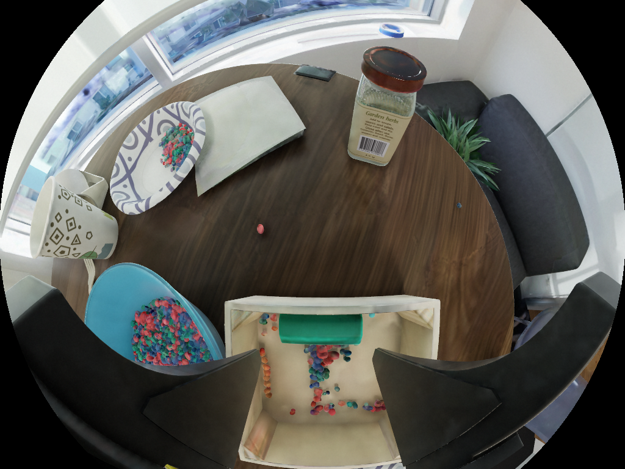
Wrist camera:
Query: Determine the distance from the napkins near [240, 118] to the surface at [494, 242]. Tell me briefly.
Result: That's roughly 31.2 centimetres.
Query: What's the z-distance of the potted plant near [471, 156] from the camera? Tell me briefly.
Result: Depth: 64.8 centimetres.
Query: So is the napkins near [240, 118] further from the camera than 9 centimetres, would you say?
Result: Yes
Query: How far does the camera sit from the patterned paper cup near [68, 225]? Tell me briefly.
Result: About 11.7 centimetres from the camera.
Query: How far away from the viewer does the paper bowl near [133, 167] sit? Tell me briefly.
Result: The paper bowl near [133, 167] sits about 20.6 centimetres away.
